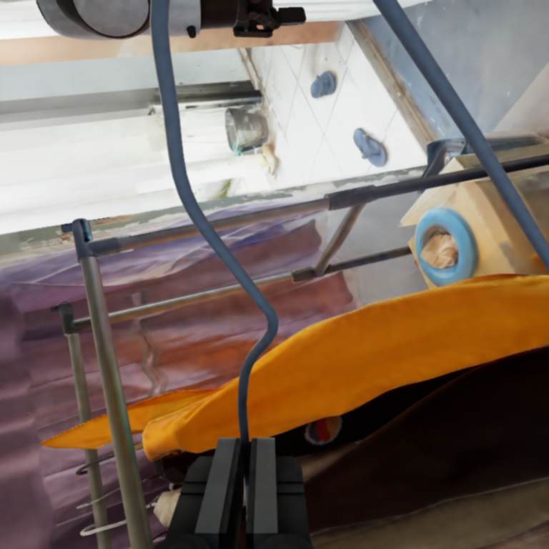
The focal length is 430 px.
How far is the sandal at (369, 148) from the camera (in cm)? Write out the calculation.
Real span: about 9.6 cm
Edges: (363, 158), (376, 138)
Span in the image = sqrt((376 - 363)^2 + (158 - 138)^2) = 24 px
Distance from the camera = focal length * real span / span in the image = 430 * 9.6 / 24 = 172.0 cm
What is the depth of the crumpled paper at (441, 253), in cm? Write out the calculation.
Real span: about 7.1 cm
Edges: (428, 240), (453, 264)
Span in the image = sqrt((453 - 428)^2 + (264 - 240)^2) = 35 px
Distance from the camera = focal length * real span / span in the image = 430 * 7.1 / 35 = 87.2 cm
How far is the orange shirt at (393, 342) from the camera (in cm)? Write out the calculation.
Real span: about 10.3 cm
Edges: (379, 301), (408, 384)
Span in the image = sqrt((408 - 379)^2 + (384 - 301)^2) = 88 px
Distance from the camera = focal length * real span / span in the image = 430 * 10.3 / 88 = 50.3 cm
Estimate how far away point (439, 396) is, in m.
0.502
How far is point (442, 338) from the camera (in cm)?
49.5
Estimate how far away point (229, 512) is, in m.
0.094
